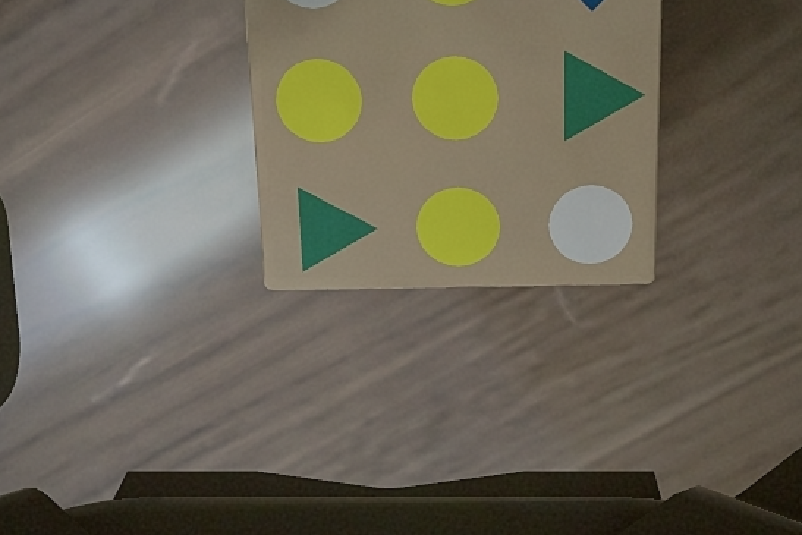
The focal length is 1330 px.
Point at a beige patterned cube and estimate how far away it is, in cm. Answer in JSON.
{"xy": [402, 119], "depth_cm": 18.3}
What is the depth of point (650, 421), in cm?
25.8
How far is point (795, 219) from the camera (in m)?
0.246
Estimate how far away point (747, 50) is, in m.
0.236
